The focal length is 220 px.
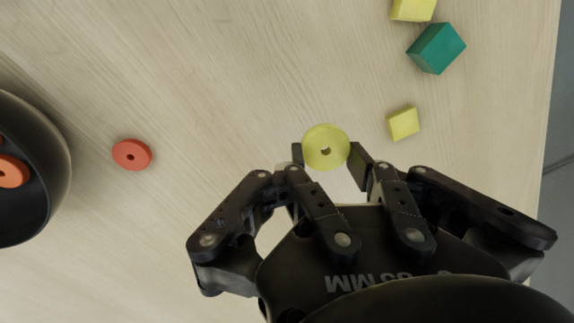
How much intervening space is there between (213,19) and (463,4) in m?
0.24

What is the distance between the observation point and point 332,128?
6.05 inches

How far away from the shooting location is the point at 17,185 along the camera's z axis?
0.772 ft

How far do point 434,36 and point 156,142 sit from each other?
298mm

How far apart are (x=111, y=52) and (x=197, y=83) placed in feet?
0.25

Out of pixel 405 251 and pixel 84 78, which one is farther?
pixel 84 78

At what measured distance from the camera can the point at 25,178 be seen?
0.24 metres

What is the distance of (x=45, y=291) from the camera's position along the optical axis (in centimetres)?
34.4

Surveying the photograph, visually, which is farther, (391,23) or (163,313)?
(163,313)

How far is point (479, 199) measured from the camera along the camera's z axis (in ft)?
0.32

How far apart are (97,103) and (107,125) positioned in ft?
0.07

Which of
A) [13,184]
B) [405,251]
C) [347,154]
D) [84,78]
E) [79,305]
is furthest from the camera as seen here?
[79,305]

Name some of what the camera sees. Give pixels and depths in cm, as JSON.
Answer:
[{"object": "yellow ring", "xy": [338, 141], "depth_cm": 15.8}, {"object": "red-orange ring", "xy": [138, 159], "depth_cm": 24.1}, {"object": "green block", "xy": [424, 53], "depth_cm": 20.3}]

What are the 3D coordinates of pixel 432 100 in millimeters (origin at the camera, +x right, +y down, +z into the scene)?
(169, -70, 253)

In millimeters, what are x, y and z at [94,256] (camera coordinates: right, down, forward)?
(-281, 138, 318)

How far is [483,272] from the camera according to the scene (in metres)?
0.07

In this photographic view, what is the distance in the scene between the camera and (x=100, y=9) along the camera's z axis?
18.3 cm

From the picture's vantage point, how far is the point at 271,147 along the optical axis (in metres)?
0.26
